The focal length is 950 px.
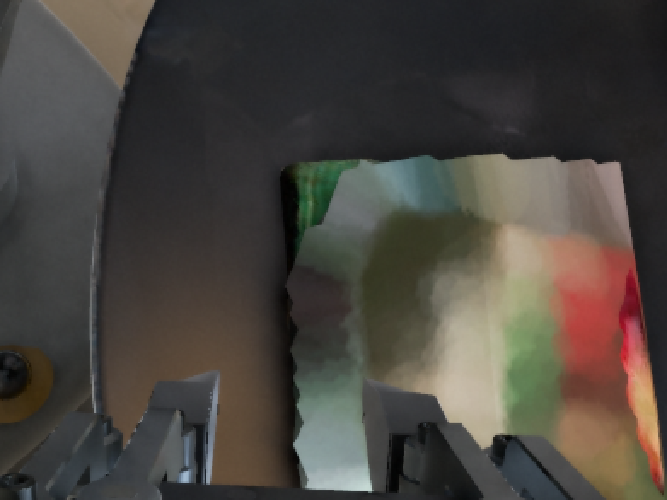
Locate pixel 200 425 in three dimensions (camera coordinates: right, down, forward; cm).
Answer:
(-2.5, 3.3, 17.5)

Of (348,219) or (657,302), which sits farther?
(657,302)

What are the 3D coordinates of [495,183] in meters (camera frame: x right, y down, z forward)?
(0.063, -0.026, 0.376)

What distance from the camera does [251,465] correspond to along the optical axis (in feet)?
1.046

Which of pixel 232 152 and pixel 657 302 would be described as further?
pixel 657 302

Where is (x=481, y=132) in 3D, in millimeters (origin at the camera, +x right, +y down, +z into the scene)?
(61, -49, 399)

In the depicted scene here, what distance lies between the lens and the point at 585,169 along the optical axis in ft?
1.312

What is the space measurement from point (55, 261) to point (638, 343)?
577mm

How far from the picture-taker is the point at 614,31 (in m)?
0.445

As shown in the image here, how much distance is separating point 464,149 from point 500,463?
0.244 meters

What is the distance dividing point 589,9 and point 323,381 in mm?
229

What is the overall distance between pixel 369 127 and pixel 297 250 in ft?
0.216

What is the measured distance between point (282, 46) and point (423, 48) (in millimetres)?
64

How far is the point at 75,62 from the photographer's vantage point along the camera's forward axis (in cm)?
90.8

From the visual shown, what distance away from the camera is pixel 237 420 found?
322 millimetres

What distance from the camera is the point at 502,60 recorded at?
41.6cm

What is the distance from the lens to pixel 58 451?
135 millimetres

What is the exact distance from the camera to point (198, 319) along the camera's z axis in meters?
0.329

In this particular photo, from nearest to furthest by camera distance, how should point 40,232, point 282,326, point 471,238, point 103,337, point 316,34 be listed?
point 103,337, point 282,326, point 471,238, point 316,34, point 40,232

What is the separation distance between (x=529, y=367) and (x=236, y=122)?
143 millimetres

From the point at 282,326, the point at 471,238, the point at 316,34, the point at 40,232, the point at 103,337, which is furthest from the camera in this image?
the point at 40,232

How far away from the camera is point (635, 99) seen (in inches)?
17.11

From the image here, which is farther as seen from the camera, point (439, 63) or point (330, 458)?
point (439, 63)
